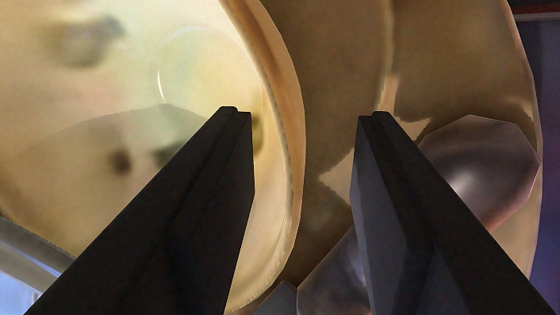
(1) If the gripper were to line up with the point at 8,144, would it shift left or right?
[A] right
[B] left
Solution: [B]
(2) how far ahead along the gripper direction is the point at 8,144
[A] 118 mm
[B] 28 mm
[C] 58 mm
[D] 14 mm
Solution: [B]
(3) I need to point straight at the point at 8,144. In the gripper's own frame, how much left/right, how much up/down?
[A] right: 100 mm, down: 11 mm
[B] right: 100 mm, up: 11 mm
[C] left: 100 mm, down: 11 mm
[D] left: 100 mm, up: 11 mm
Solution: [C]
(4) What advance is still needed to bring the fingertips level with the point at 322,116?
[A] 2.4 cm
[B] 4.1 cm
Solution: [B]
